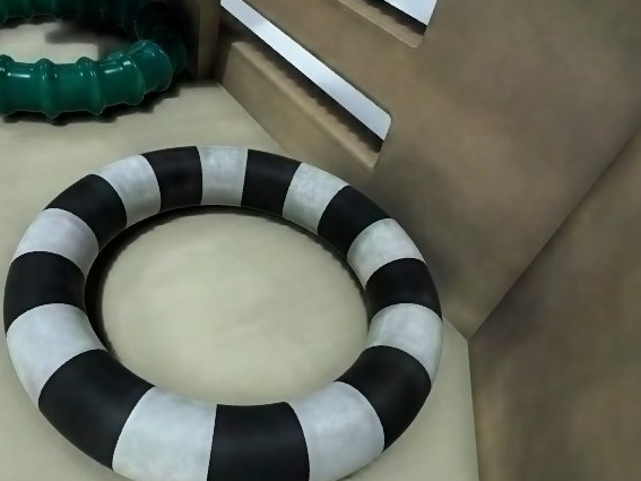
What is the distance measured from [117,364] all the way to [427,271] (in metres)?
0.046

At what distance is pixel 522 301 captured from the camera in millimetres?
66

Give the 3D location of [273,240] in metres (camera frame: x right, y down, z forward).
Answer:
(-0.009, 0.000, 0.086)

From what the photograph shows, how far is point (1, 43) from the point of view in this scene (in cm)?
11.6

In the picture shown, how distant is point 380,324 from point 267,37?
12.3 centimetres

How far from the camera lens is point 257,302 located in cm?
7.4

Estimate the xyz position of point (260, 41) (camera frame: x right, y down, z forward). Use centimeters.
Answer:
(-1.5, -4.7, 11.8)

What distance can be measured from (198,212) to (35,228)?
0.100ft

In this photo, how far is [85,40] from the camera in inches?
5.00

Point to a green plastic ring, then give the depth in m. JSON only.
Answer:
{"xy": [152, 62], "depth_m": 0.106}

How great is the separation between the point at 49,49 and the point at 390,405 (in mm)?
121

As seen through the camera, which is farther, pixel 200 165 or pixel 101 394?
pixel 200 165

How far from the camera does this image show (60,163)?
8.8 cm

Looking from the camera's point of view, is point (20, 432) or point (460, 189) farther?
point (460, 189)

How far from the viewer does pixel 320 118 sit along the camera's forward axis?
9.7 centimetres

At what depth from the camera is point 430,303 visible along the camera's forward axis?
0.068 metres

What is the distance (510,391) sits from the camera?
0.062 metres

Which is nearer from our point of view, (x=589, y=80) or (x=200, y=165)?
(x=589, y=80)
